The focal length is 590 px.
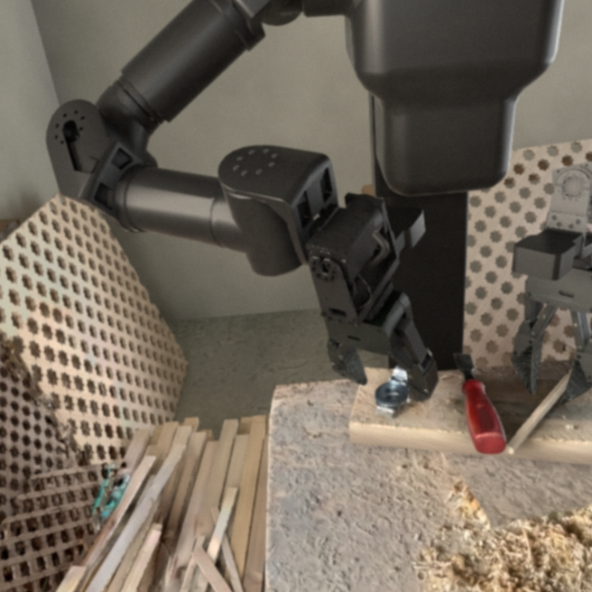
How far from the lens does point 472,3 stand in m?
0.691

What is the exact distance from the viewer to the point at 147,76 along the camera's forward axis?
2.341ft

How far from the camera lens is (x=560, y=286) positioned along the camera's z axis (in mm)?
647

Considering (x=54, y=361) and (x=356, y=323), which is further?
(x=54, y=361)

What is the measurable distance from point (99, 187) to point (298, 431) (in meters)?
0.387

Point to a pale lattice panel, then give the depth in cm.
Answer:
(101,420), 180.8 cm

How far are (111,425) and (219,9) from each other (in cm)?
145.1

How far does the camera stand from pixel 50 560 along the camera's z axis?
4.438ft

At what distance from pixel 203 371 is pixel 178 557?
1.196m

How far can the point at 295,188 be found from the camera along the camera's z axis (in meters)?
0.536

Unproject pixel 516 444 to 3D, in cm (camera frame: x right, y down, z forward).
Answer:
(24.5, 16.5, 65.7)

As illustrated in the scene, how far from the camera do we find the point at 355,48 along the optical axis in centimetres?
74.7

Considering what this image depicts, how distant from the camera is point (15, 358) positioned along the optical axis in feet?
5.233

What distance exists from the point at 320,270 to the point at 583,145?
6.799ft

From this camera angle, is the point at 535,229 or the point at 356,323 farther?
the point at 535,229

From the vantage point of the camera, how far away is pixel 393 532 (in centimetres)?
61.9

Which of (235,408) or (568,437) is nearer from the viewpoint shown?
(568,437)

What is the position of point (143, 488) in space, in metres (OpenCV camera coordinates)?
(-0.421, 0.534, 1.655)
